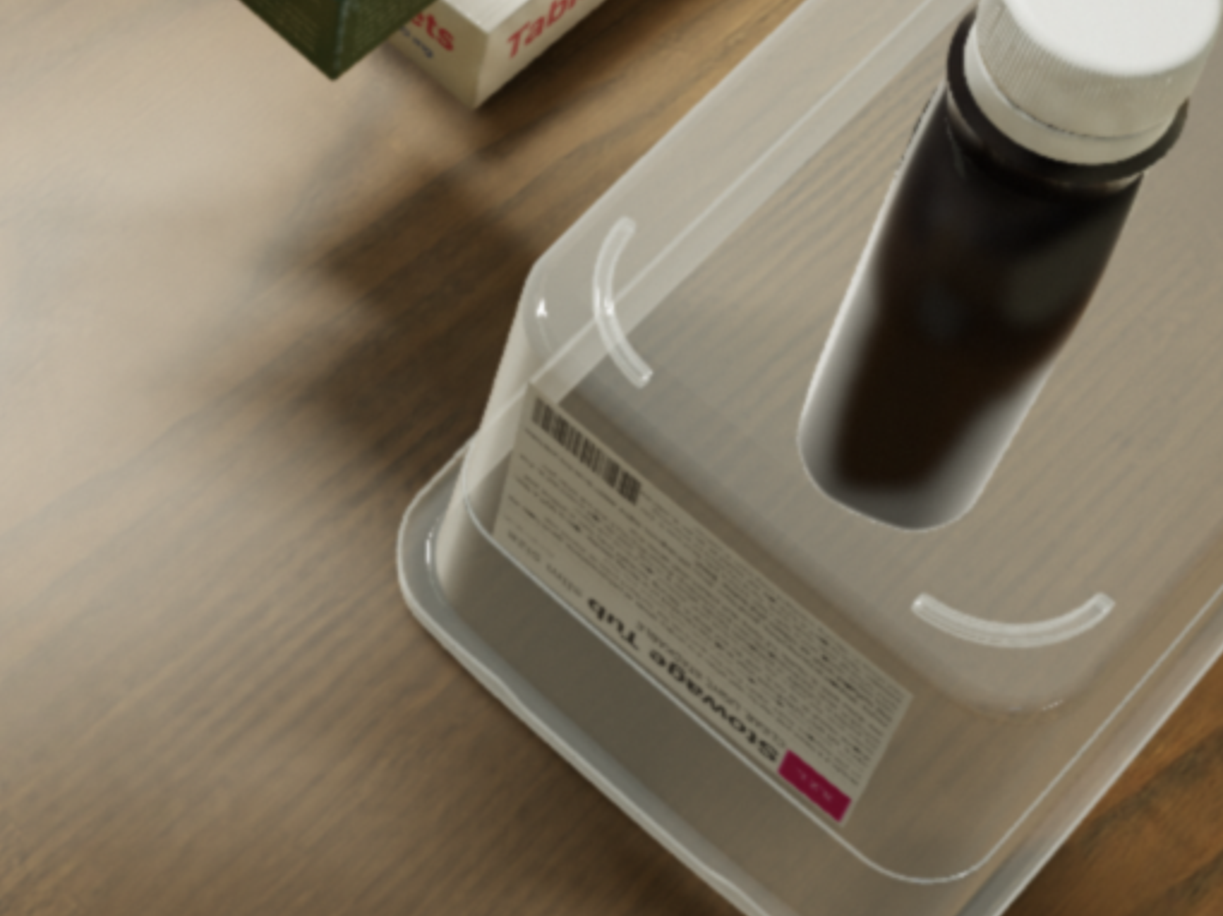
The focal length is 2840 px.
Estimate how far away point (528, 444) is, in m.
0.487
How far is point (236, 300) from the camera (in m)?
0.583
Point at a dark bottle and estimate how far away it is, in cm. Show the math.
Pixel: (960, 332)
Edge pixels: (868, 239), (1074, 328)
Apparent size = sqrt((1074 - 868)**2 + (328 - 239)**2) = 224 px
True size ~ 3.1 cm
Distance = focal length * true size / apparent size = 2840 * 3.1 / 224 = 39.3 cm
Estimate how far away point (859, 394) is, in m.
0.420
